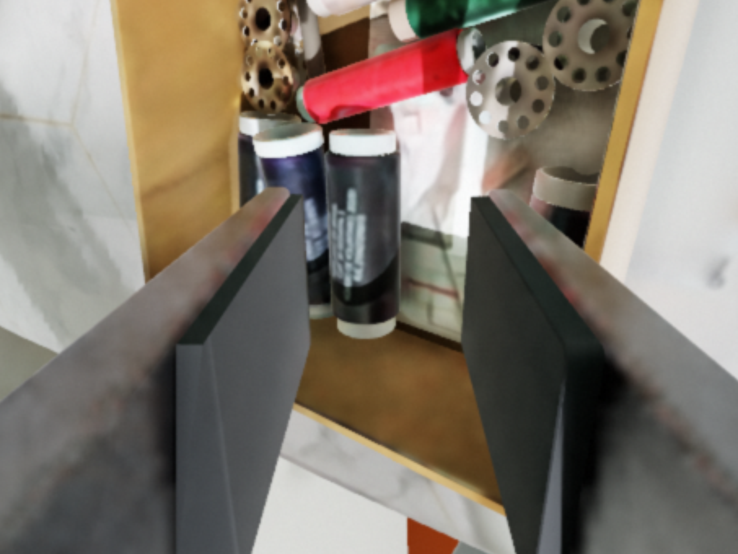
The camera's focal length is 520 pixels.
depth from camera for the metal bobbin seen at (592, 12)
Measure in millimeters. Estimated at 101 mm.
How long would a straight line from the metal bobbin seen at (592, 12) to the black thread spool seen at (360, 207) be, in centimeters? I get 6.9 cm.
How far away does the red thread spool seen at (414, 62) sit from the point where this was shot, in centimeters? That's 12.4 cm.
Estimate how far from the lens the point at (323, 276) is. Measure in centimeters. About 16.0 cm from the camera.
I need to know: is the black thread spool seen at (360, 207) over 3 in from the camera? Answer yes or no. yes
